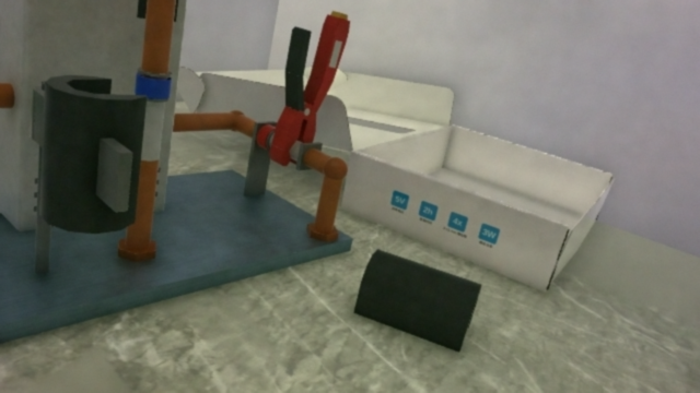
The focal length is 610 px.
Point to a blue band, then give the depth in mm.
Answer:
(154, 87), 368 mm

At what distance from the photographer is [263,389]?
12.95 inches

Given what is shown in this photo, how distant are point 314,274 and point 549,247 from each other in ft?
0.653

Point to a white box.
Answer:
(493, 217)

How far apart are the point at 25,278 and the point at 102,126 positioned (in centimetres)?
14.1

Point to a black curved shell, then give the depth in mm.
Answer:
(421, 294), 405 mm

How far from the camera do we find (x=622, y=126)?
2.496 ft

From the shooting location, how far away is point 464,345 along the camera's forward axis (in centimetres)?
41.3

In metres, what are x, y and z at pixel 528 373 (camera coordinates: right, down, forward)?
(0.116, 0.115, 0.397)

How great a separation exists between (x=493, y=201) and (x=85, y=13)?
0.343 meters

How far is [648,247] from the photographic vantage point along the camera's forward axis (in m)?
0.696

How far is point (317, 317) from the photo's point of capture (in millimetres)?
409

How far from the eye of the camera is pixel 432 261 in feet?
1.753

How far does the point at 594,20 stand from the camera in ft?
2.481

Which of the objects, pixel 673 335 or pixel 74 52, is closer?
pixel 74 52

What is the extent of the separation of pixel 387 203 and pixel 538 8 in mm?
386

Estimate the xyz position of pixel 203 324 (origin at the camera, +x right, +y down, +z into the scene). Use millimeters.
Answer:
(-89, 79, 374)

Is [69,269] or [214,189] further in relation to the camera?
[214,189]

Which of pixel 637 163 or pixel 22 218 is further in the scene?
pixel 637 163

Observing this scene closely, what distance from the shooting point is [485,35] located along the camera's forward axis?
2.716ft
